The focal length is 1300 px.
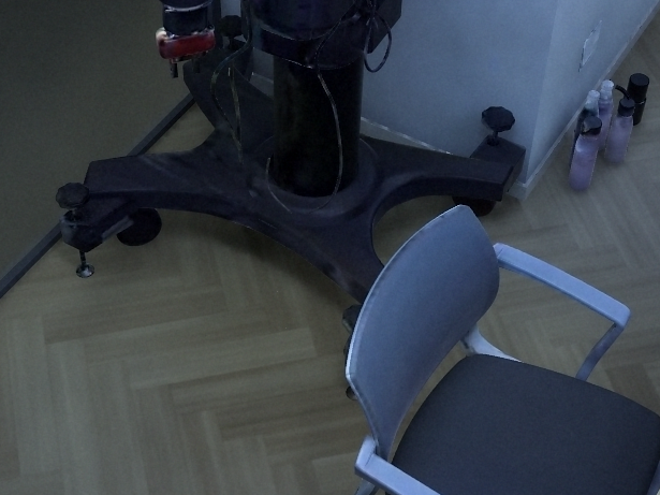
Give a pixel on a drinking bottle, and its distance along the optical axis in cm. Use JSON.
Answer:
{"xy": [589, 130], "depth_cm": 336.0}

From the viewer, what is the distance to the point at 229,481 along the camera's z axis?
291.0cm

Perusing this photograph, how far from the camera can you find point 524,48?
3.16 m

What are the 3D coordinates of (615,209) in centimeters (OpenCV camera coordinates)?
(75.1, -10.0, 348.0)

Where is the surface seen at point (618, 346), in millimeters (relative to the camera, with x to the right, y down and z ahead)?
(693, 237, 3182)

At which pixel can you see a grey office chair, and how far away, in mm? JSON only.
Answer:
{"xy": [558, 438], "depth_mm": 2461}

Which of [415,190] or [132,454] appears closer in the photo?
[132,454]

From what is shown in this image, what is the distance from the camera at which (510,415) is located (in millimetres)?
2493

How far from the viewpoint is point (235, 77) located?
3.46 metres

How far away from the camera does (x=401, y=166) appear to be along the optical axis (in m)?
3.23

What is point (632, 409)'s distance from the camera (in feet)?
8.22

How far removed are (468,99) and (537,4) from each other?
0.39m

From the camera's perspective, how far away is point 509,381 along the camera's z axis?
2.54 metres

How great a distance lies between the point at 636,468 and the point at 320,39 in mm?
1039

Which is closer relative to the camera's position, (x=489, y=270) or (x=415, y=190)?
(x=489, y=270)

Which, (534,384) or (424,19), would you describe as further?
(424,19)

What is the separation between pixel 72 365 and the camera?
3112 mm

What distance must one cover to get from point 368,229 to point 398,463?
32.03 inches

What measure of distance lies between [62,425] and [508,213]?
129.0cm
